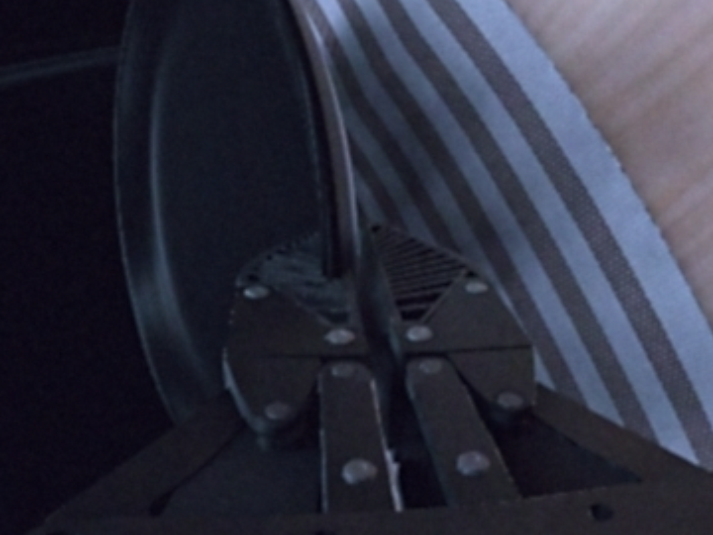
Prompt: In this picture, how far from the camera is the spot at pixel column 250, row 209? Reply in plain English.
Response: Roughly 202 millimeters.

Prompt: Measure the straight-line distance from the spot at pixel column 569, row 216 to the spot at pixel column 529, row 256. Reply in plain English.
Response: I get 25 millimeters.

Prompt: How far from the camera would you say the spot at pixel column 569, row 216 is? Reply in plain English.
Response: It's roughly 198 millimeters from the lens.

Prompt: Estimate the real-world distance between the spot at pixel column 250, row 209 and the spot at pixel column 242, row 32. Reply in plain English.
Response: About 59 millimeters.

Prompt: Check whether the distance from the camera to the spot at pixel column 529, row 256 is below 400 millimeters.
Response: yes

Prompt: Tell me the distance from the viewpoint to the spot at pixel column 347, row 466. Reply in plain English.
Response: The depth is 72 millimeters.

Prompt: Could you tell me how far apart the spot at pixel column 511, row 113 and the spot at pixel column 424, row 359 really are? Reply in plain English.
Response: That's roughly 129 millimeters.

